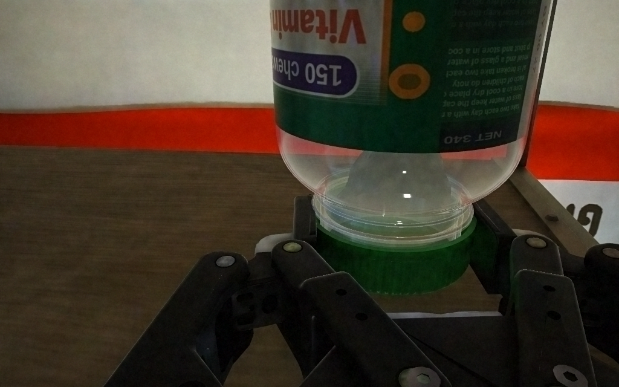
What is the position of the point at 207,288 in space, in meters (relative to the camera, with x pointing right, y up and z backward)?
(-0.025, -0.023, -0.105)

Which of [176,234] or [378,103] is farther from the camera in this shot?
[176,234]

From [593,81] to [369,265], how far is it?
78.7 centimetres

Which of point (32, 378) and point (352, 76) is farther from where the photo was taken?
point (32, 378)

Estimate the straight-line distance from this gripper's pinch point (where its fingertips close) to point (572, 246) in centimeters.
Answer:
12.8

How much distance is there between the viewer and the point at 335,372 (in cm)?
8.3

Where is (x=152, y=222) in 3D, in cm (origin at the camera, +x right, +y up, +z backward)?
(-9.8, -1.8, -27.1)

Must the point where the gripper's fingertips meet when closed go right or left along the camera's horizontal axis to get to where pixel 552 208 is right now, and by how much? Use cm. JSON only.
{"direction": "right", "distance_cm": 13.1}

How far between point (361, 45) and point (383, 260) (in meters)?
0.063

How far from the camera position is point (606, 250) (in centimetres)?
11.8

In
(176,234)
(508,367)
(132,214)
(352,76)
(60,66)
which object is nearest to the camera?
(508,367)

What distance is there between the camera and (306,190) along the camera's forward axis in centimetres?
31.5

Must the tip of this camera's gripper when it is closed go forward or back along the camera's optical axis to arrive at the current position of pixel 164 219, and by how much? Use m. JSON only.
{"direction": "forward", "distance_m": 0.101}

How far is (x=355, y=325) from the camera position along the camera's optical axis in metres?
0.085

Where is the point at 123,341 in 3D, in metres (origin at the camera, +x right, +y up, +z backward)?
(-0.075, -0.059, -0.174)

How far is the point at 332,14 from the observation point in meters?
0.100

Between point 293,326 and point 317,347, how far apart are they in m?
0.023

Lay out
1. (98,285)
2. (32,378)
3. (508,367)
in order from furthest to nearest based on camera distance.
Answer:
(98,285) → (32,378) → (508,367)

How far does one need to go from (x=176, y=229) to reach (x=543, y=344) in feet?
0.720

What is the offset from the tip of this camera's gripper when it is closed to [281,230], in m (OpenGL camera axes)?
(-0.045, -0.015, -0.086)

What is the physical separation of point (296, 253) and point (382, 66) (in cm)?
5.3

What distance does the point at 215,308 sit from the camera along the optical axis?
10.1 cm

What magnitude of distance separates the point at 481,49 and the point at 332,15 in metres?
0.035

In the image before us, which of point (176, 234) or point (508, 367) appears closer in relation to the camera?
point (508, 367)

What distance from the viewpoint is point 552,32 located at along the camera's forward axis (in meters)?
0.711

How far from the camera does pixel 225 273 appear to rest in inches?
4.37

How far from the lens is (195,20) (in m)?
0.755
